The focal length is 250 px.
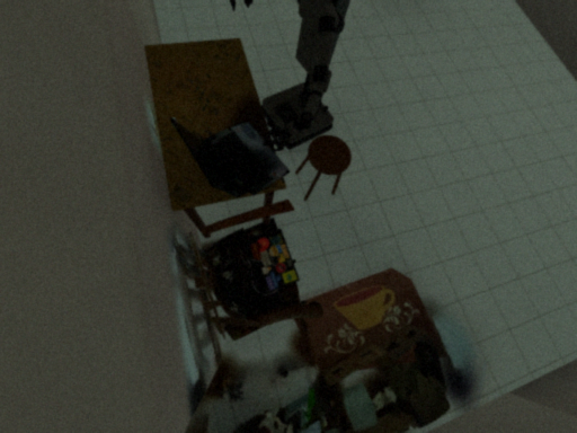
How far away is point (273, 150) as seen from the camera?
51.87 inches

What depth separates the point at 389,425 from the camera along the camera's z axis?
4.823 feet

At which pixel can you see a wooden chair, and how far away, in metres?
(238,327), 1.078 metres

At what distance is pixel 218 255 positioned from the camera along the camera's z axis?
1.480 meters

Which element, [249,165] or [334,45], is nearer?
[249,165]

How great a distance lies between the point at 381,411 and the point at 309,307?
3.436 feet

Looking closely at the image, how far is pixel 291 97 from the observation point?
216.4cm

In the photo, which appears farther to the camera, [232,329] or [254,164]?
[254,164]

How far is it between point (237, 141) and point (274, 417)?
1.648 metres

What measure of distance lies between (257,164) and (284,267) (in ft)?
2.030

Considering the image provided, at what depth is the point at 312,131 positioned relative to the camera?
6.953 feet

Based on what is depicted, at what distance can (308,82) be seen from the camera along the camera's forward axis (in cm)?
194.9

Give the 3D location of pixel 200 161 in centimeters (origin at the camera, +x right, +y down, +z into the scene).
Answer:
(-36.2, -22.3, 102.0)

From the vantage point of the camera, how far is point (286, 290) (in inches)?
57.83

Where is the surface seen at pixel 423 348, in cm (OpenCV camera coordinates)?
(90.4, 88.9, 167.5)

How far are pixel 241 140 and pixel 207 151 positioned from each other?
18.2 centimetres

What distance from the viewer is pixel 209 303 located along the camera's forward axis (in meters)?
1.162

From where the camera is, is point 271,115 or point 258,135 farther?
point 271,115

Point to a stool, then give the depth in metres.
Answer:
(326, 161), 1.692 metres
